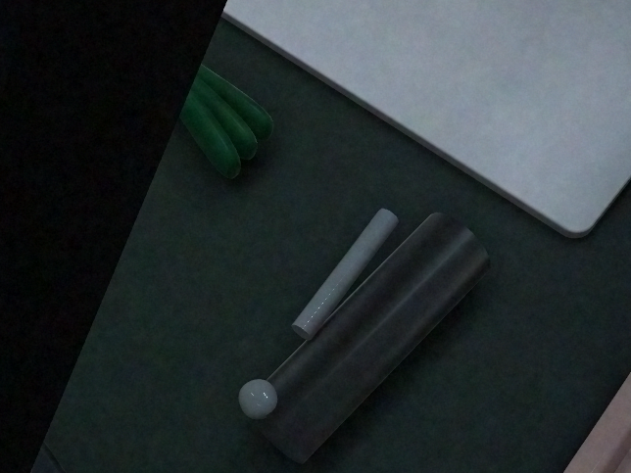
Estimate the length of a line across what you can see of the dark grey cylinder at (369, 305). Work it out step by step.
Actual size: about 9.4 cm
Edge pixels: (255, 425), (454, 219)
Size in pixels = sqrt((454 - 255)^2 + (425 - 219)^2) = 286 px
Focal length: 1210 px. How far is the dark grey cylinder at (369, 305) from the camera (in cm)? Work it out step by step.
Distance = focal length * actual size / size in pixels = 1210 * 9.4 / 286 = 39.8 cm
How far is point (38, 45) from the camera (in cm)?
13.6
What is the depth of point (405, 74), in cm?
44.6
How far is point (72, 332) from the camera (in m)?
0.20
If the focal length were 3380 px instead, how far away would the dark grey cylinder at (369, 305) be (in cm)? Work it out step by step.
Distance = focal length * actual size / size in pixels = 3380 * 9.4 / 286 = 111.1 cm
